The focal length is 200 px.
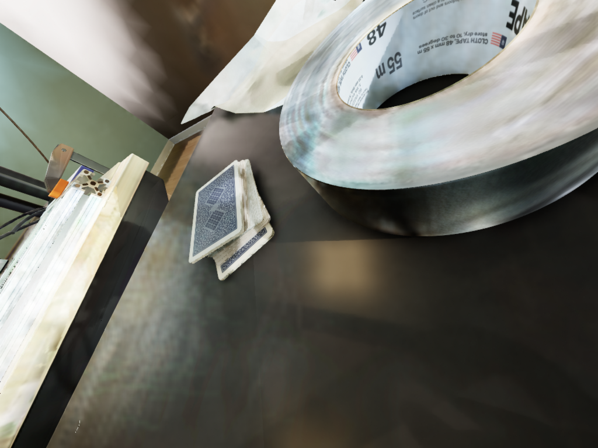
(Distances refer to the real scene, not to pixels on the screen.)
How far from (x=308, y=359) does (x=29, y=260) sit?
405 mm

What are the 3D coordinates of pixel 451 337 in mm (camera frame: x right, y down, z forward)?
(61, 46, 81)

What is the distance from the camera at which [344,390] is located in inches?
3.66

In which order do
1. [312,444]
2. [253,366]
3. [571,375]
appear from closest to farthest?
[571,375], [312,444], [253,366]

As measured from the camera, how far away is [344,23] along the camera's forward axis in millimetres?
136

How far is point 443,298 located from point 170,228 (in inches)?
11.56

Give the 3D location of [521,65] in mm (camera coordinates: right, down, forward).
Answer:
(70, -50, 63)

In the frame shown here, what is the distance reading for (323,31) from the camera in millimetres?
250

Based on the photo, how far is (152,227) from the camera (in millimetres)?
382

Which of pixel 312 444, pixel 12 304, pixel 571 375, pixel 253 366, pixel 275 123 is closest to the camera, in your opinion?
pixel 571 375

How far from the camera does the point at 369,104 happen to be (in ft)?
0.477

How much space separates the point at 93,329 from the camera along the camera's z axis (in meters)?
0.295

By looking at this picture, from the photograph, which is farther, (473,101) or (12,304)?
(12,304)

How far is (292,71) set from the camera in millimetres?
252

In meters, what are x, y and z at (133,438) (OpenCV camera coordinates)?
(-0.125, 0.162, 0.152)

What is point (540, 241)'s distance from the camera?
78mm

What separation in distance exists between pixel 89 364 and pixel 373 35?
41.5cm

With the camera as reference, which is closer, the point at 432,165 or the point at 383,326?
the point at 432,165

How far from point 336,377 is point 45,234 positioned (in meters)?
0.429

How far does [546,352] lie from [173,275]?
261 millimetres

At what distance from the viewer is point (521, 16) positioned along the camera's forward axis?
8.2cm

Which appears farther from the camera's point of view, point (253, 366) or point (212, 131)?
point (212, 131)

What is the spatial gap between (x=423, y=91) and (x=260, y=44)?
0.999 ft
